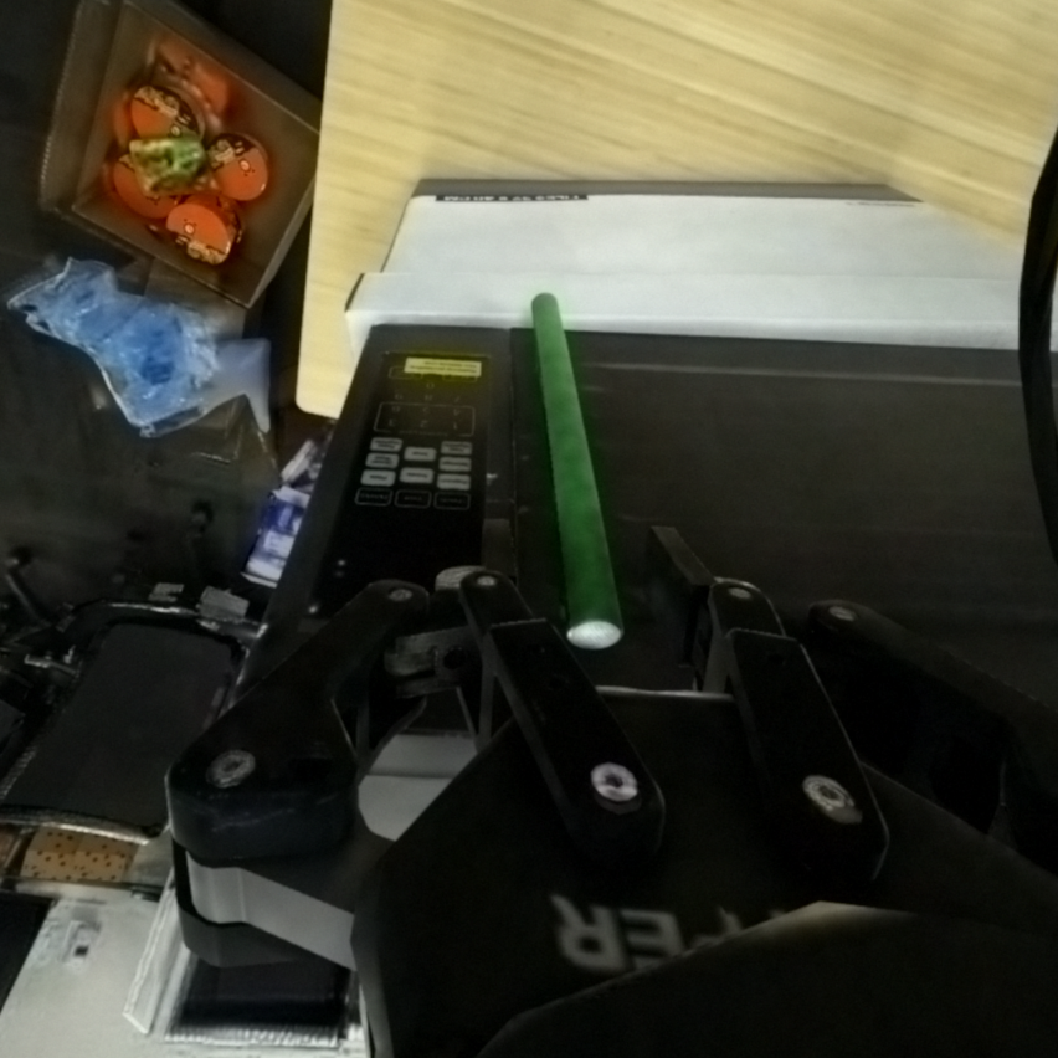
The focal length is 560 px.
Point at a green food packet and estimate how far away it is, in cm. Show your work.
Position in the image: (179, 158)
Edge pixels: (134, 169), (209, 163)
Span in the image = √((209 − 134)² + (169 − 163)²) = 75 px
Real span ≈ 17.2 cm
Depth = focal length × real span / span in the image = 560 × 17.2 / 75 = 128.4 cm
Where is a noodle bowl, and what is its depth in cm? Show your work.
Position in the image: (245, 164)
Edge pixels: (215, 174), (266, 154)
Span in the image = √((266 − 215)² + (174 − 154)²) = 55 px
Real span ≈ 12.5 cm
Depth = focal length × real span / span in the image = 560 × 12.5 / 55 = 127.3 cm
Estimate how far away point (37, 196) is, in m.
1.382
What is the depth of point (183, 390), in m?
1.471
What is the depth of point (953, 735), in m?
0.097
